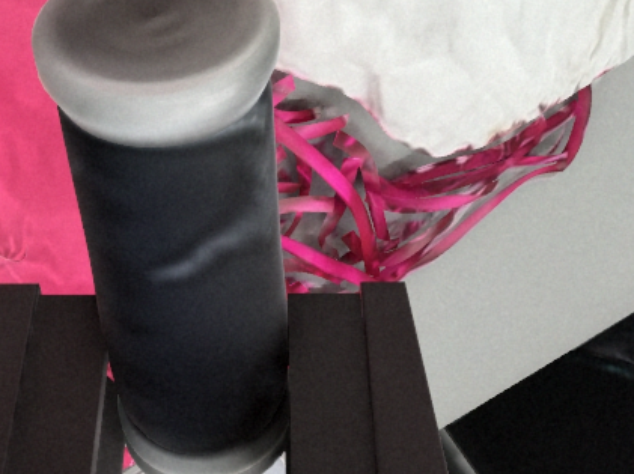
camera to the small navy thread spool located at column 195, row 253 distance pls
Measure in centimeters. 9.1 cm
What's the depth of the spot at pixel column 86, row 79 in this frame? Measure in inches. 3.1 in
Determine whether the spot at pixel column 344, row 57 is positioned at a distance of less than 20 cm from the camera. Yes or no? No
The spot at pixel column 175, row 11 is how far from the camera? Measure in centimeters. 8.3 cm
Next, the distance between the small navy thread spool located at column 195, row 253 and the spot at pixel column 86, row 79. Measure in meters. 0.019 m
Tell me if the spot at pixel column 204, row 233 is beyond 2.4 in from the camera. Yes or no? Yes
